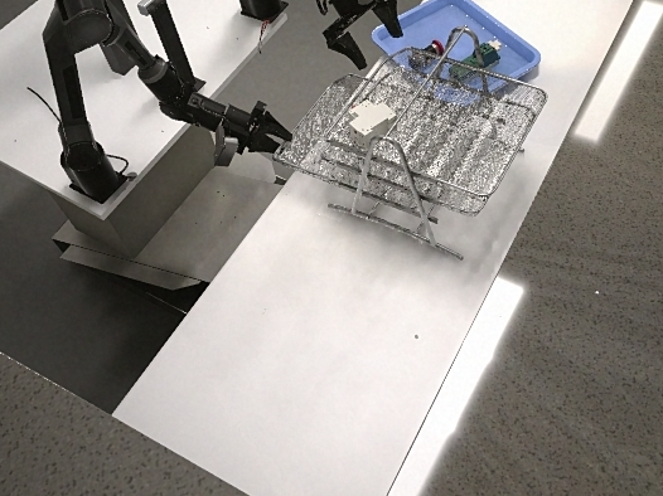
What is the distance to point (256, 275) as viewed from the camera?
1286mm

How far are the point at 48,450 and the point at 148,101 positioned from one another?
82.6 cm

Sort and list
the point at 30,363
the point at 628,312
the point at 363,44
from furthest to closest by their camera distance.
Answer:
the point at 363,44 > the point at 30,363 > the point at 628,312

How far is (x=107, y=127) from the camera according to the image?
154.7 cm

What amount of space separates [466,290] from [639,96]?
0.505 metres

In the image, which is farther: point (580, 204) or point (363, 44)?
point (363, 44)

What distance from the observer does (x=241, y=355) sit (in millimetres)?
1200

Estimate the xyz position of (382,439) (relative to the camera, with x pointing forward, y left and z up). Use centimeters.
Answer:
(109.0, -8.0, -30.1)

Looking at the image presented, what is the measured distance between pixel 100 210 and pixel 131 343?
82.2 centimetres

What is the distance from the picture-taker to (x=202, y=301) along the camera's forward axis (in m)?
1.269

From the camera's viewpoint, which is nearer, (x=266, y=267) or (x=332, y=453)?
(x=332, y=453)

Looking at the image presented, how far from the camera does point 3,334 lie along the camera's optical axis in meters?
2.212

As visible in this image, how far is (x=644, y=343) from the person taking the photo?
1.025m

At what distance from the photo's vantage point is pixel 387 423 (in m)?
1.103

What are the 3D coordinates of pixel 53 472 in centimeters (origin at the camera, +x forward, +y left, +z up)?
(102.7, 40.3, -32.7)

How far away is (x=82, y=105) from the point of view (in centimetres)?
125.5

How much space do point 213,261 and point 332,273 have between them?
0.821m
